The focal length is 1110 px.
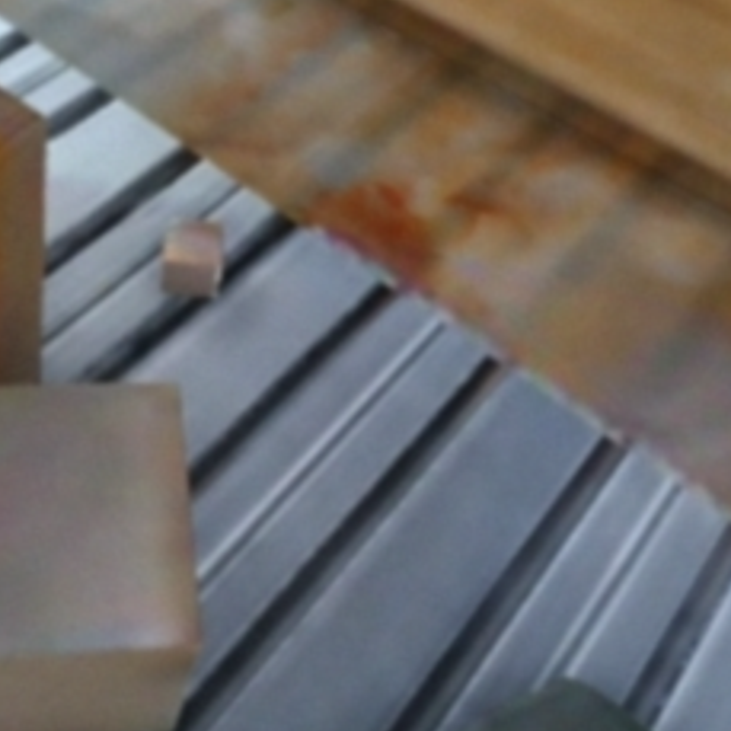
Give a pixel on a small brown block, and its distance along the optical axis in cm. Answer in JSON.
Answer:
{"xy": [189, 253], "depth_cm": 32.1}

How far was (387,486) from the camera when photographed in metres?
0.330

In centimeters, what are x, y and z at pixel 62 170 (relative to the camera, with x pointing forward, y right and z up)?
(34.9, -9.8, 6.3)

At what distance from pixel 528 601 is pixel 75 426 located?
134 mm

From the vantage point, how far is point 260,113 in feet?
1.256

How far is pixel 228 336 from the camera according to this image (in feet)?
1.081

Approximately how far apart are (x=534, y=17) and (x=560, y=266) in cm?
11.0

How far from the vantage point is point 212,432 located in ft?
1.021

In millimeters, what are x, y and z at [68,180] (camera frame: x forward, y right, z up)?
(347, -95, 59)

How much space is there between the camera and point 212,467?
0.319 meters

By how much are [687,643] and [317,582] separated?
10.1 cm

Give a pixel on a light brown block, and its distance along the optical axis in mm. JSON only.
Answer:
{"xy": [106, 620], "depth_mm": 216}

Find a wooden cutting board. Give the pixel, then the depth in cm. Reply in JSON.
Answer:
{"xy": [649, 36], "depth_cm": 43.0}

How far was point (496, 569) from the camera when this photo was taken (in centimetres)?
31.0

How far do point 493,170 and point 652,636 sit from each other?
0.530 feet

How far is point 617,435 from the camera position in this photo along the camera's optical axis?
0.343 metres

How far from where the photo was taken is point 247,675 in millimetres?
291
